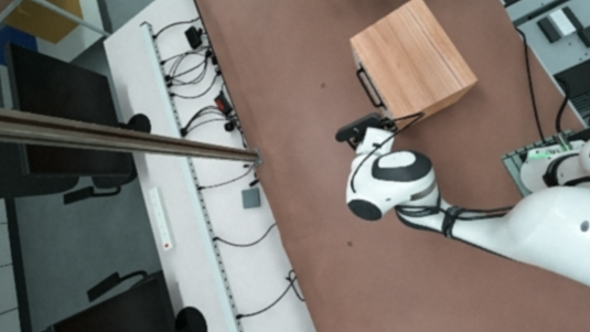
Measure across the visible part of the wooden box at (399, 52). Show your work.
Real size ~ 37.2 cm
Edges: (379, 20), (437, 111)
Apparent size = sqrt((437 - 379)**2 + (111 - 20)**2) = 108 px
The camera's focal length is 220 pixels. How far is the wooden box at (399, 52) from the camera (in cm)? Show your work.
Depth = focal length * real size / apparent size = 220 * 37.2 / 108 = 75.8 cm
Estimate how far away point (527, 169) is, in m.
0.747
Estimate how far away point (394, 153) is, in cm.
45.3
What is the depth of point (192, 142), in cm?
69.8
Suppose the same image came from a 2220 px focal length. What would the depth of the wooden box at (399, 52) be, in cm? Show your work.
Depth = focal length * real size / apparent size = 2220 * 37.2 / 108 = 764.7 cm
